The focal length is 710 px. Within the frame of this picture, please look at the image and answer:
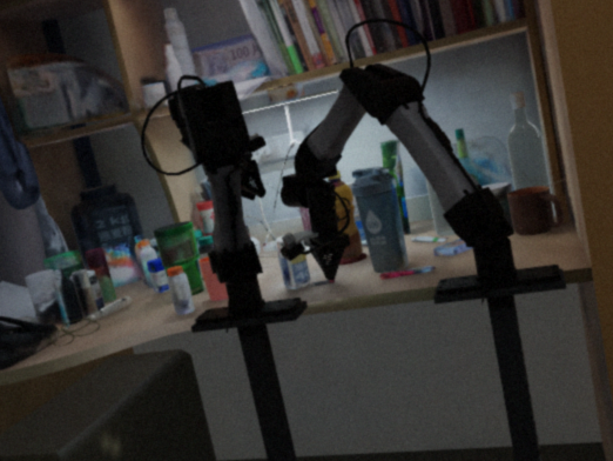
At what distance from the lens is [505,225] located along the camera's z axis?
3.947ft

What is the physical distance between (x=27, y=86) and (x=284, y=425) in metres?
1.19

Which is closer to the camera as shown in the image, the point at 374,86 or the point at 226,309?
the point at 374,86

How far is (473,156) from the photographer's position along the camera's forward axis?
5.917 ft

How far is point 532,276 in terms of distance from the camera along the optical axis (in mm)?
1160

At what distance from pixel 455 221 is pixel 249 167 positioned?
465mm

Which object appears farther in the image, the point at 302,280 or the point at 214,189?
the point at 302,280

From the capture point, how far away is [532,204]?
154.5 cm

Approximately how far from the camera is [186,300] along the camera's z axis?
4.955 ft

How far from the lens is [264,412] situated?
135.3cm

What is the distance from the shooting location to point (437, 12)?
5.323 feet

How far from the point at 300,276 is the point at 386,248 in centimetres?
19.6

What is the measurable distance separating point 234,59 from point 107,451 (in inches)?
42.34

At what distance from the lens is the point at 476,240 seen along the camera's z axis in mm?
1163

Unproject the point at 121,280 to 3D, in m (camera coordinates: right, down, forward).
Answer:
(-0.528, 0.142, 2.005)

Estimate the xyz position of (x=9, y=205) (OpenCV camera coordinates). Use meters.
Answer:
(-0.753, -0.064, 1.779)

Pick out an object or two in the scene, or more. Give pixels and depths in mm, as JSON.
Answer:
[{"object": "book", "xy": [264, 13], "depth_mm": 1761}]
